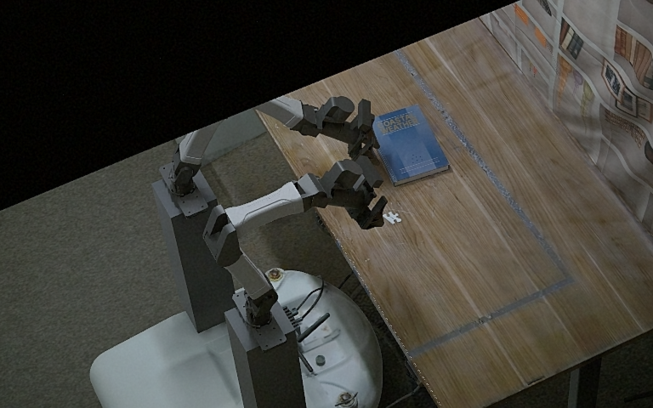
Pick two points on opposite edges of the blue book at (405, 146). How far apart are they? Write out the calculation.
Real size ≈ 17.1 cm
Edge pixels: (380, 159), (432, 133)
Size in pixels = √((432 - 380)² + (159 - 133)²) = 58 px
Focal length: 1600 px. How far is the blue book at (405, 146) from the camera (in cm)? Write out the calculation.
Depth = focal length × real size / size in pixels = 1600 × 17.1 / 58 = 471.7 cm
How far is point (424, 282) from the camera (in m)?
4.221
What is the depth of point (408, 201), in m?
4.392
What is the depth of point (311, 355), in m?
4.828
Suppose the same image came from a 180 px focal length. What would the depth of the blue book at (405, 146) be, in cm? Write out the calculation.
Depth = focal length × real size / size in pixels = 180 × 17.1 / 58 = 53.1 cm
